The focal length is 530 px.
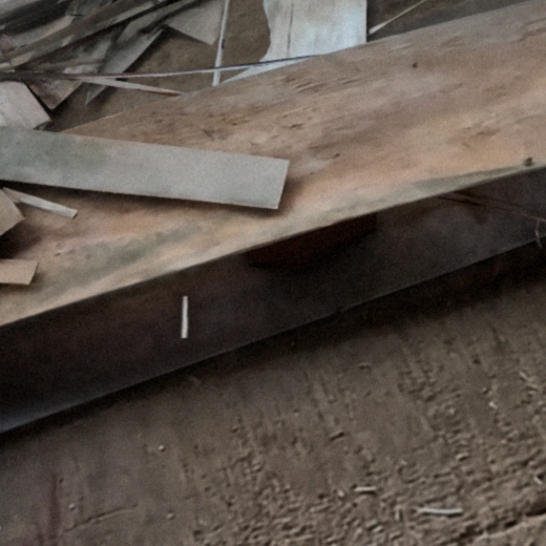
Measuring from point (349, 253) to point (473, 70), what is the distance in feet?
0.530

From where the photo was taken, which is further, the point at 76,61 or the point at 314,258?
the point at 76,61

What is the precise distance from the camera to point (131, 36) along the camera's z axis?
0.507 meters

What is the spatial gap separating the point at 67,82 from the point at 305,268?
11.74 inches

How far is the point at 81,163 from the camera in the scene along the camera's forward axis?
1.239ft

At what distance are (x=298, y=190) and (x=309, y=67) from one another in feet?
0.347

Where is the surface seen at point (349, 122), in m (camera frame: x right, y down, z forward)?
(0.054, -0.106, 0.368)

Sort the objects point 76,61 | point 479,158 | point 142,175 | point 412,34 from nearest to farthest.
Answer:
point 479,158
point 142,175
point 412,34
point 76,61

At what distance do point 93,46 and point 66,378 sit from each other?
0.329m

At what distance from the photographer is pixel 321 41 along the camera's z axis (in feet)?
1.556

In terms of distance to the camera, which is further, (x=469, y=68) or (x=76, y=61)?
(x=76, y=61)

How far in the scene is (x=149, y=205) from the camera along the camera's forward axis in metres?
0.363

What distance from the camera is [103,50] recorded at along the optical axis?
0.509m

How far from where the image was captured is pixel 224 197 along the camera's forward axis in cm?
34.9

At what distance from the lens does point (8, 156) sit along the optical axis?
39.0cm

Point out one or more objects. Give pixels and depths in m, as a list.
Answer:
- pale veneer strip (171,173): 0.363 m

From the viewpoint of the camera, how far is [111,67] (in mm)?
491

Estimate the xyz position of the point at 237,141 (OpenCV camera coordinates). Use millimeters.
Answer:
(-25, -94, 375)
